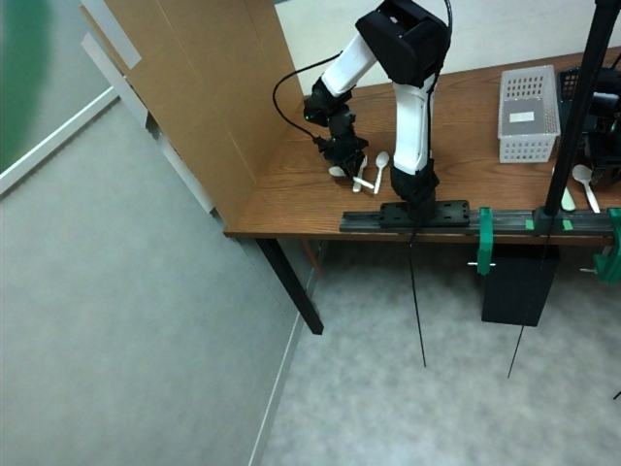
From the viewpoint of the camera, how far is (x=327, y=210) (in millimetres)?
973

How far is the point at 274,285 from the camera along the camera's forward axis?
1351mm

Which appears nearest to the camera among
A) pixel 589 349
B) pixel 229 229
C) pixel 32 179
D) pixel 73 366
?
pixel 32 179

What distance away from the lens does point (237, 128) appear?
41.86 inches

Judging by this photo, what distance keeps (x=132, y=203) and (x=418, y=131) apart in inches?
24.18

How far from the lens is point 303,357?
1494 mm

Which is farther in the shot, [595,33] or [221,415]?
[221,415]

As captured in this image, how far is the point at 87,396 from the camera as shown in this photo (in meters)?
0.670

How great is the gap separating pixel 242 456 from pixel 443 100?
1389 mm

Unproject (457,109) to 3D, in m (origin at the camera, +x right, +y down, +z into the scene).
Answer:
(0.478, -0.402, 1.118)

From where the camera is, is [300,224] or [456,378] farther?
[456,378]

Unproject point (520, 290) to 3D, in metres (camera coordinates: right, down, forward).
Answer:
(0.711, 0.196, 1.165)

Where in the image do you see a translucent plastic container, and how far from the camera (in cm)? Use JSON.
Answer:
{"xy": [524, 117], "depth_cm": 98.5}

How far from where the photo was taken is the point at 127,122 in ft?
2.438

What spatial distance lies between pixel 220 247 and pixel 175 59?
0.510 m

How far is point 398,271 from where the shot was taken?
64.94 inches

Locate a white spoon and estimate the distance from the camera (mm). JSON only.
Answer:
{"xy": [584, 173], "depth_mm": 796}

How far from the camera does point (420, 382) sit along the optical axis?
1.291m

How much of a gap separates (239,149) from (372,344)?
0.950 meters
